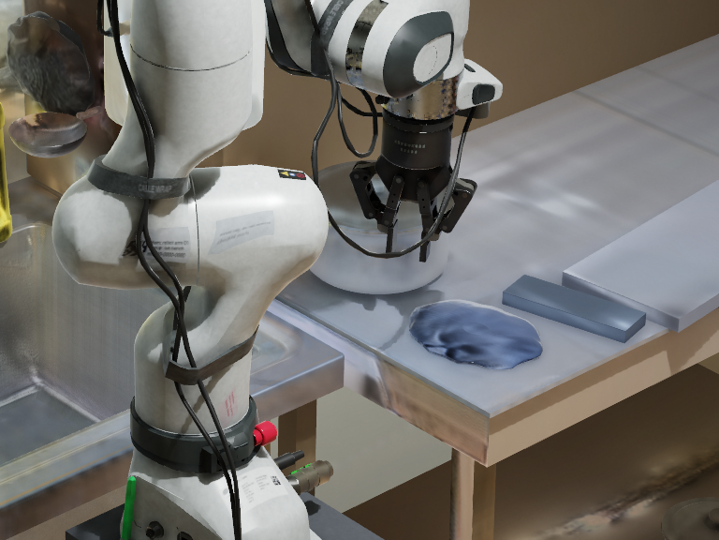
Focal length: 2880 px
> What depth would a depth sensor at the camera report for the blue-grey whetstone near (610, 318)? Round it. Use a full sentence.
The camera is separated from the blue-grey whetstone near (610, 318) by 3.2 meters.
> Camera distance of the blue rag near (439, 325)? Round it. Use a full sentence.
Along the camera's viewing axis, the blue rag near (439, 325) is 3.2 meters out.
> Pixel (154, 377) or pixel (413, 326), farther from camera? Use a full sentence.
In terms of distance to the camera, between pixel (154, 377) and pixel (413, 326) the larger belongs to pixel (413, 326).
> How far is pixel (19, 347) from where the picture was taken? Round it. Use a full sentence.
Looking through the camera, pixel (19, 347) is about 3.5 meters away.
